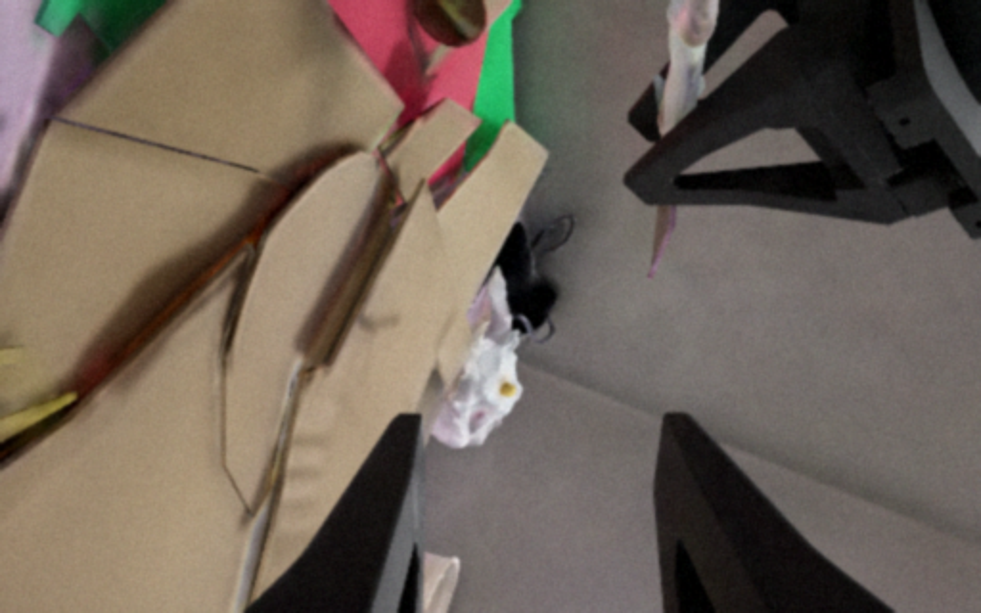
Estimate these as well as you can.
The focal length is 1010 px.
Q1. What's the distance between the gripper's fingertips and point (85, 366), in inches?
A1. roughly 9.0 in

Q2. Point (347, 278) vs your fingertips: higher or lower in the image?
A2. higher

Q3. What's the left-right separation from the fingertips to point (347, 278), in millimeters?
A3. left: 72 mm

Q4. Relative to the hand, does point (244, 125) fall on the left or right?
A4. left

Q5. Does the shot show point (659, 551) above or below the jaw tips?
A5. below

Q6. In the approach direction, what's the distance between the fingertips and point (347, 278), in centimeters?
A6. roughly 29.0 cm

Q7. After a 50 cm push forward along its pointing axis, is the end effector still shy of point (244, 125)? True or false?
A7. false

